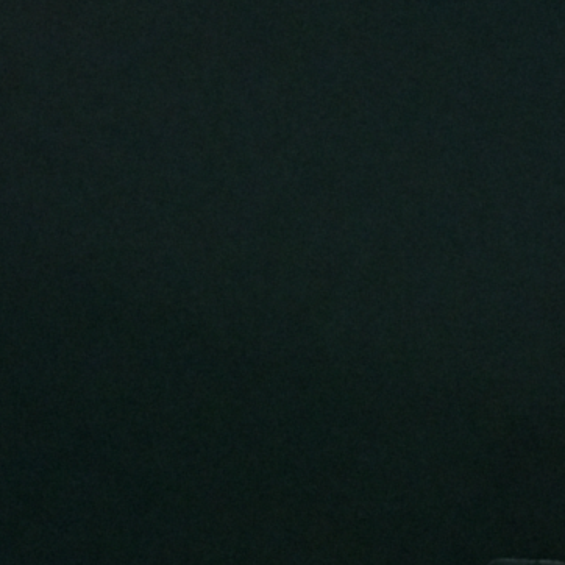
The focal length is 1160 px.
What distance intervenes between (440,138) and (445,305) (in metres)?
0.033

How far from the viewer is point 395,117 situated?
220 millimetres

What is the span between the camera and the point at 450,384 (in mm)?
210

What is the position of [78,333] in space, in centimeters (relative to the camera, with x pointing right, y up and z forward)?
(-3.4, -0.8, 19.3)

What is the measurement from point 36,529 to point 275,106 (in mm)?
86

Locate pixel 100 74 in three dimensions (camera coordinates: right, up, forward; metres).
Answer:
(-0.032, 0.036, 0.205)

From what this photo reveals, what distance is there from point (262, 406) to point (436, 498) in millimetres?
35

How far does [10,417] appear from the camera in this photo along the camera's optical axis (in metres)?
0.187

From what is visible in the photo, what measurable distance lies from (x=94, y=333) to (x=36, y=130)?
3.6 cm

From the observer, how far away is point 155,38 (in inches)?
8.26

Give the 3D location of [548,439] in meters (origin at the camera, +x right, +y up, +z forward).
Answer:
(0.049, -0.029, 0.212)

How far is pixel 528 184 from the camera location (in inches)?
8.82

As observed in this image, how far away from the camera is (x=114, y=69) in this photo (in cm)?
20.6

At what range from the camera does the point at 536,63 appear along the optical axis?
23.1 centimetres

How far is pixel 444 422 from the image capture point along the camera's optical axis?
208 millimetres

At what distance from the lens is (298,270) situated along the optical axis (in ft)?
0.679
